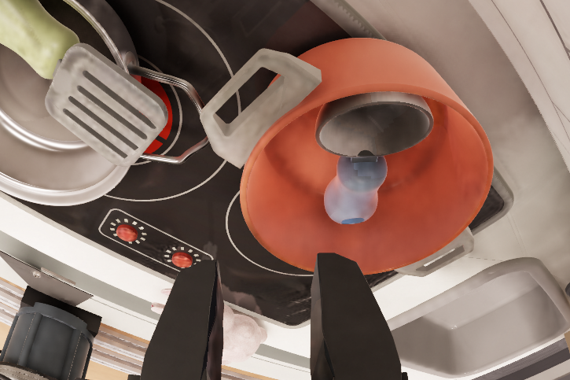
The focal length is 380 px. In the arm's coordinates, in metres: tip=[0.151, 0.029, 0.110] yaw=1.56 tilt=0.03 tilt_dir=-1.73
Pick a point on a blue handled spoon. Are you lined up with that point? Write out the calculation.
Blue handled spoon: at (345, 131)
Going straight down, the gripper lands at: (270, 153)
Offset right in the image ≈ 0.025 m
Offset up in the image ≈ 0.026 m
Image right, in the arm's axes = (cos(yaw), sin(yaw)) = (cos(1.56), sin(1.56)) = (0.011, 1.000)
Image up, in the arm's axes = (-sin(yaw), cos(yaw)) = (-1.000, 0.011)
Move = offset right × image right + offset up × image up = 0.025 × (0.011, 1.000) + 0.026 × (-1.000, 0.011) = (-0.026, 0.025) m
Goal = tip + move = (0.151, 0.029) + (-0.026, 0.025) = (0.125, 0.054) m
Distance to move = √((-0.026)² + 0.025²) = 0.036 m
Lined up (within 0.02 m)? 0.036 ≥ 0.02, so no
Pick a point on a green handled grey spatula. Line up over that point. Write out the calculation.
Green handled grey spatula: at (91, 105)
Going straight down, the gripper lands at: (270, 153)
Offset right in the image ≈ -0.055 m
Offset up in the image ≈ 0.041 m
Image right, in the arm's axes = (cos(yaw), sin(yaw)) = (cos(1.56), sin(1.56)) = (0.011, 1.000)
Image up, in the arm's axes = (-sin(yaw), cos(yaw)) = (-1.000, 0.011)
Move = offset right × image right + offset up × image up = -0.055 × (0.011, 1.000) + 0.041 × (-1.000, 0.011) = (-0.042, -0.055) m
Goal = tip + move = (0.151, 0.029) + (-0.042, -0.055) = (0.109, -0.026) m
Distance to move = √((-0.042)² + (-0.055)²) = 0.069 m
Already lined up (within 0.02 m)? 0.069 ≥ 0.02, so no
